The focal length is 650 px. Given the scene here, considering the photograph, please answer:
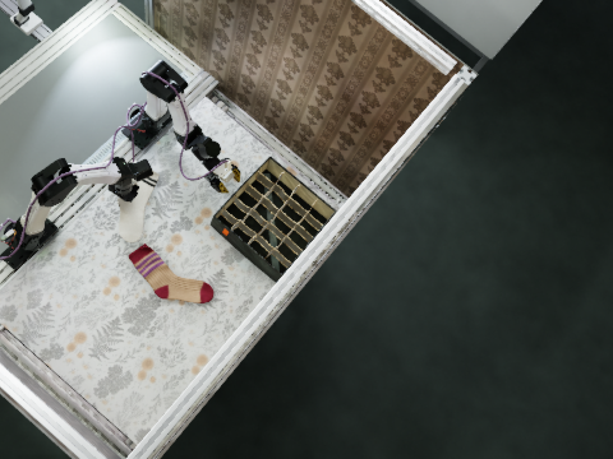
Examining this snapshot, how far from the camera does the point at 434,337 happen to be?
10.525ft

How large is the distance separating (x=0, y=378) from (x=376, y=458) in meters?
2.13

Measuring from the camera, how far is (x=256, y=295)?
2.29 meters

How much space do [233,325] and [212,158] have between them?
0.59m

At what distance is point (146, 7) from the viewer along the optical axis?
243.3 cm

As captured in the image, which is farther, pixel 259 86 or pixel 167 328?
pixel 259 86

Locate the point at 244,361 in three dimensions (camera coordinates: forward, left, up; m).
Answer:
(2.979, 0.286, -0.610)

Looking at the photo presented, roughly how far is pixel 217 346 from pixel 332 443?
1.03 metres

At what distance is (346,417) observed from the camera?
3.00 meters

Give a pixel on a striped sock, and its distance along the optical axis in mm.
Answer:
(158, 276), 2227 mm

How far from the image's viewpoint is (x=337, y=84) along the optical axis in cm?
203.2

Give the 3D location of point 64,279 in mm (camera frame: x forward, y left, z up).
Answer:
(2167, 821, -171)

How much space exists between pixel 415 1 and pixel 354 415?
6.222 feet

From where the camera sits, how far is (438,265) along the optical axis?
3332 millimetres

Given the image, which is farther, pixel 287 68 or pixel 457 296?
pixel 457 296

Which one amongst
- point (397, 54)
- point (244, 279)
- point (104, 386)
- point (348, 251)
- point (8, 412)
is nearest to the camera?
point (397, 54)

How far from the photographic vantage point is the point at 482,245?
3.42 metres

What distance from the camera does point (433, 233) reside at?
3383 mm
